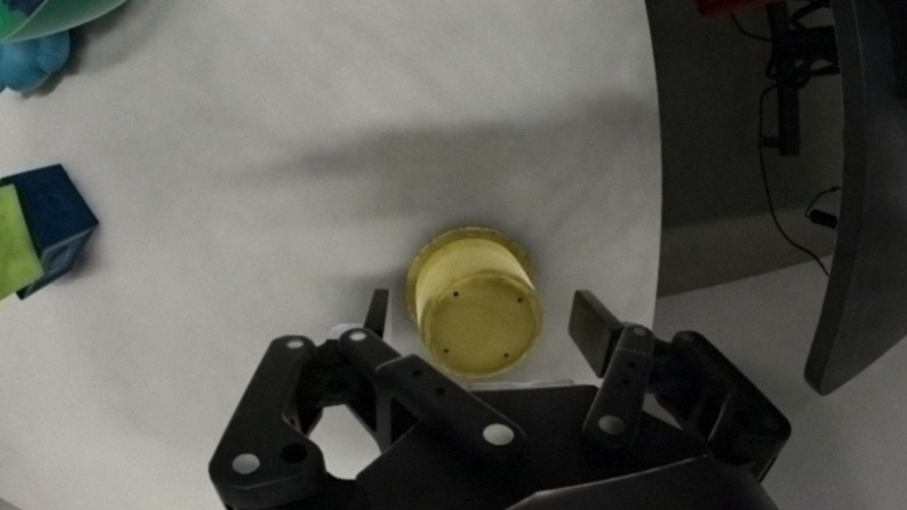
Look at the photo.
Q: Would lining up on the surface at <67, 211> mean heading right?
A) Yes B) No
A: B
Q: How far off is the surface at <613, 98> from the hand's fingertips?
A) 7.3 centimetres B) 21.4 centimetres C) 12.5 centimetres
A: C
Q: Looking at this photo, what's the depth of the surface at <67, 211>?
A) 29.3 centimetres B) 51.0 centimetres C) 88.6 centimetres D) 16.9 centimetres
A: D
Q: What's the end-effector-frame vertical offset between the gripper's line and the surface at <67, 211>?
A) down: 4.5 centimetres B) up: 4.5 centimetres
A: B
